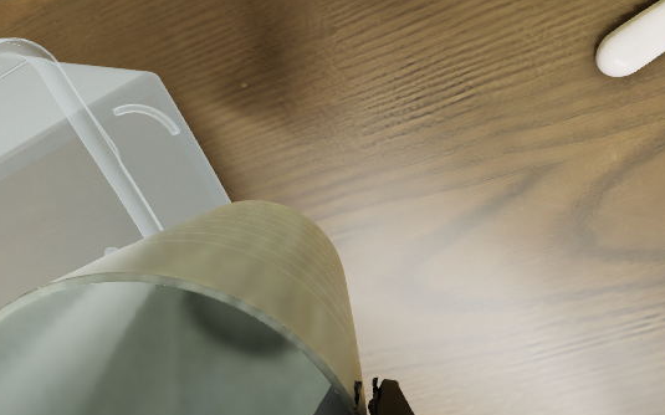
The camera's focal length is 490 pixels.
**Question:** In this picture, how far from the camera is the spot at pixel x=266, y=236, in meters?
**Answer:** 0.111m.

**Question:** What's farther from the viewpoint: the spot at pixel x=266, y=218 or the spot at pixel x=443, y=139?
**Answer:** The spot at pixel x=443, y=139.

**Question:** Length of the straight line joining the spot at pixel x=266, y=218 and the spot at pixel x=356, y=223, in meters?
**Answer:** 0.148m.

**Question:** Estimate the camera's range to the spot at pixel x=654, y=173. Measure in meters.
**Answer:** 0.241m.

